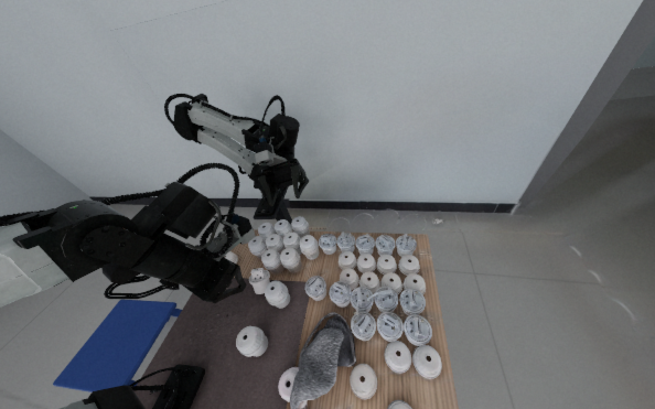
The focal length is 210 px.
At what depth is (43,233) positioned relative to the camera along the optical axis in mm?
198

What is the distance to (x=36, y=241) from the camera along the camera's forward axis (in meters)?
0.196

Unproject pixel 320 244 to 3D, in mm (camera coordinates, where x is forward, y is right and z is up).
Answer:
(568, -17, -107)

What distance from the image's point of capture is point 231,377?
42.8 centimetres

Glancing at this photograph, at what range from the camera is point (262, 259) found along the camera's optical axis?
540mm

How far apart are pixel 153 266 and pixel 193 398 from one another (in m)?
0.315

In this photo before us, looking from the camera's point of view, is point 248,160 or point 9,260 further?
point 248,160

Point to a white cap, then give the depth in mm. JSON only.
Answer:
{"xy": [286, 395], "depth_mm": 366}

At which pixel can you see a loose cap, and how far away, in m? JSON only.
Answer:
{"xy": [423, 366], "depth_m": 0.354}

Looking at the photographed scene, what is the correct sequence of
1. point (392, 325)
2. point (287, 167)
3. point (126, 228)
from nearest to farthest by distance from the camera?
point (126, 228) < point (392, 325) < point (287, 167)

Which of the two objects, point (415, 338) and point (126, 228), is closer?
point (126, 228)

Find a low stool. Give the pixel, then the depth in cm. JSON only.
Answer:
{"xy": [121, 354], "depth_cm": 76.2}

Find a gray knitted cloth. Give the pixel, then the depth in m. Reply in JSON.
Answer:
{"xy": [337, 333], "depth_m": 0.411}

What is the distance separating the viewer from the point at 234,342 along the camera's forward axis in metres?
0.473

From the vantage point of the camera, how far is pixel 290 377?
37.8 centimetres

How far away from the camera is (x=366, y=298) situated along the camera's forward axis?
44.3 centimetres

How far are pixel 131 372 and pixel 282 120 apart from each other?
0.943 m

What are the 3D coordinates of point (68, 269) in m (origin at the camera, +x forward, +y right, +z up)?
(0.217, -0.252, -0.064)

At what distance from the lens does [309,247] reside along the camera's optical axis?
0.542 meters

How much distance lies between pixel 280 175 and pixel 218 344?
411 mm

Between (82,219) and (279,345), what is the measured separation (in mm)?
393
